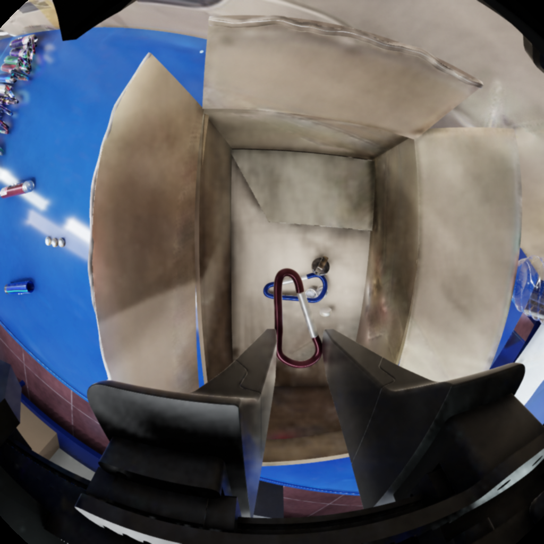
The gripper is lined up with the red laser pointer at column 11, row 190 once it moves 28 cm left and 10 cm up.
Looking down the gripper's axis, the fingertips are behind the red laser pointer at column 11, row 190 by 8 cm.
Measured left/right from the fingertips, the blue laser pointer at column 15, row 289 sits 30 cm left.
